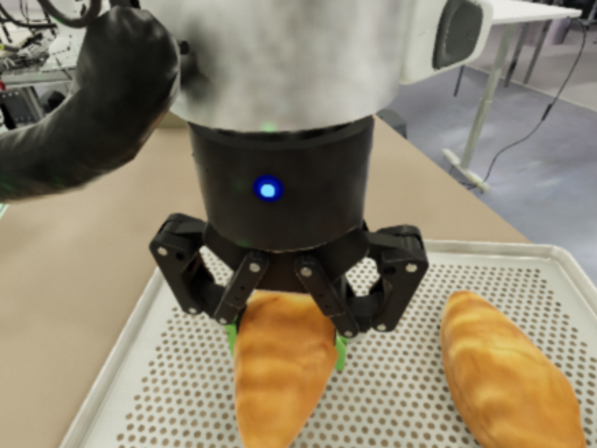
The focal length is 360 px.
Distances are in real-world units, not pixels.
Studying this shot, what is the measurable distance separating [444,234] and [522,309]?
0.375 ft

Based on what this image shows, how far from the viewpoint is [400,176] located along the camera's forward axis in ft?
1.698

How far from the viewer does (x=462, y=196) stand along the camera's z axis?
47.7 cm

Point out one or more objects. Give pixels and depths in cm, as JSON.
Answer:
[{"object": "brown bread", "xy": [510, 374], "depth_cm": 23.2}]

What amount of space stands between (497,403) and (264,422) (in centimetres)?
14.9

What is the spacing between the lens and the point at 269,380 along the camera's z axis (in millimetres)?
191

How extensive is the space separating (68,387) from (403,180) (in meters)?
0.447

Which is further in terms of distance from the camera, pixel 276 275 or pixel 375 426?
pixel 375 426

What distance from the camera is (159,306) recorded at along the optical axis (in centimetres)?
32.4

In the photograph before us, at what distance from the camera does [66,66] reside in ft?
5.242

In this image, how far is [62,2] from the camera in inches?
59.58

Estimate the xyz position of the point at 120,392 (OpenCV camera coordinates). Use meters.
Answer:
(-0.135, 0.128, 0.257)

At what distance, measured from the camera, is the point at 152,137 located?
0.639m

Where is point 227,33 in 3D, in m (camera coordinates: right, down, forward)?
(-0.018, -0.047, 0.090)

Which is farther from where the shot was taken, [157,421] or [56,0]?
[56,0]

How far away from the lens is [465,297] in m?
0.293

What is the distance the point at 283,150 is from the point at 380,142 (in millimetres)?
525

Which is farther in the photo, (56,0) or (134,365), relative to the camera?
(56,0)
